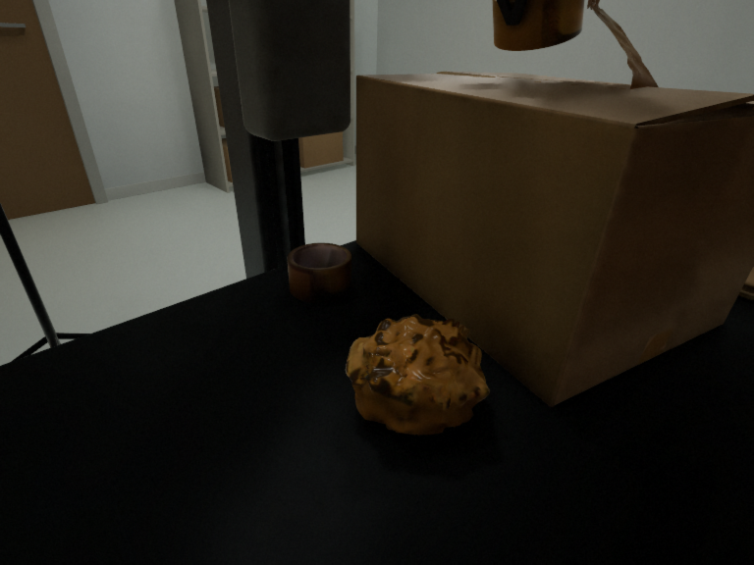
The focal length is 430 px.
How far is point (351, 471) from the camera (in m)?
0.337
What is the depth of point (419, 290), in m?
0.562
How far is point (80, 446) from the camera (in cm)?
35.1
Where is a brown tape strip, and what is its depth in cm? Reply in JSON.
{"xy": [647, 79], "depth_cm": 40.4}
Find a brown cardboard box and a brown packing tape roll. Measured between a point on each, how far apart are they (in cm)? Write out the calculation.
Brown cardboard box: at (600, 234), depth ≈ 31.6 cm
Brown packing tape roll: at (318, 262), depth ≈ 60.2 cm
Offset in the image plane ≈ 24.6 cm
Depth offset = 60.2 − 31.6 = 28.6 cm
Distance = √(offset in the image plane² + depth offset²) = √(24.6² + 28.6²) = 37.7 cm
